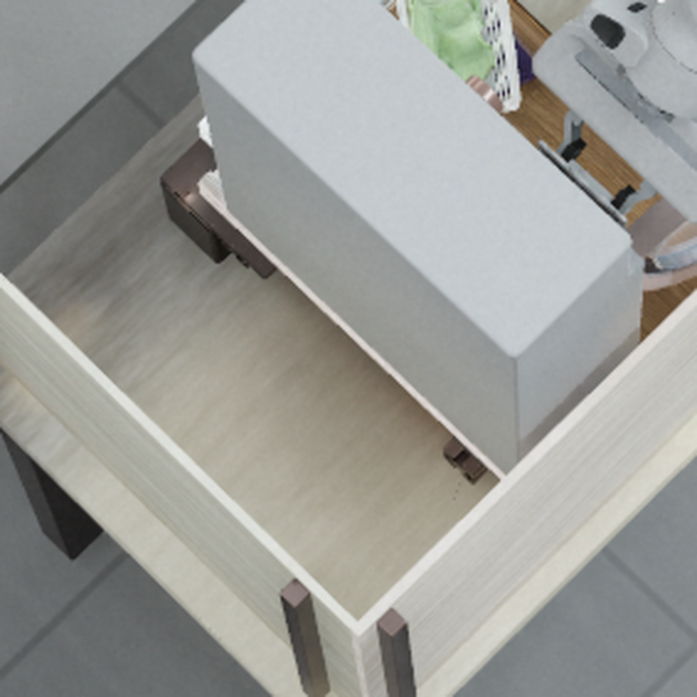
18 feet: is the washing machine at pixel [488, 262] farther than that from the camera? No
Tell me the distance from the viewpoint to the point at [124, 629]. 17.6 feet
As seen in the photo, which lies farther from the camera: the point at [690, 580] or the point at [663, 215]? The point at [690, 580]
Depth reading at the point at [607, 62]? 13.3 feet
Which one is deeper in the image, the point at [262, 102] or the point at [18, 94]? The point at [18, 94]
